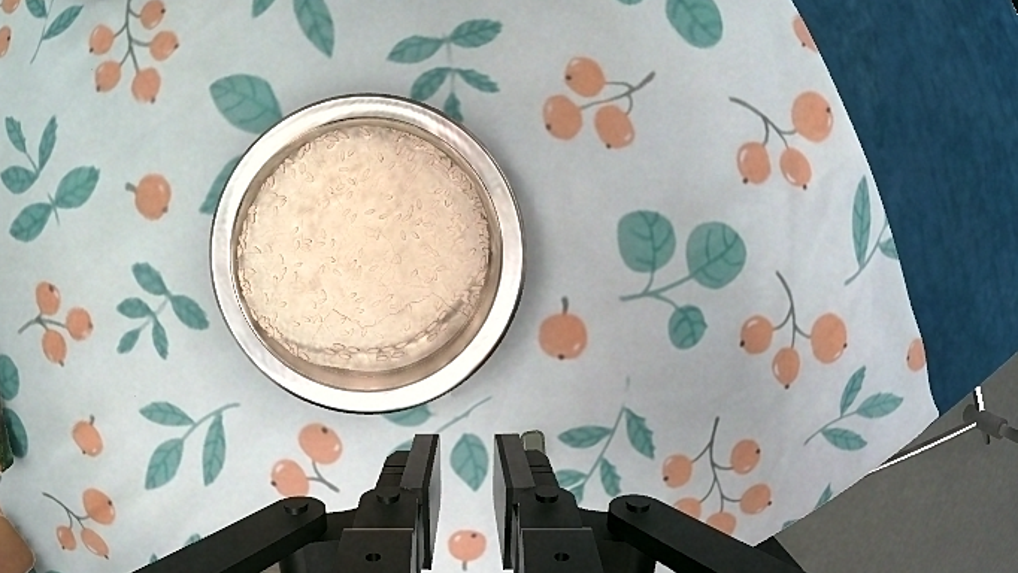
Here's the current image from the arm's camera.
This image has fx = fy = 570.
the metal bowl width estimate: 136 millimetres
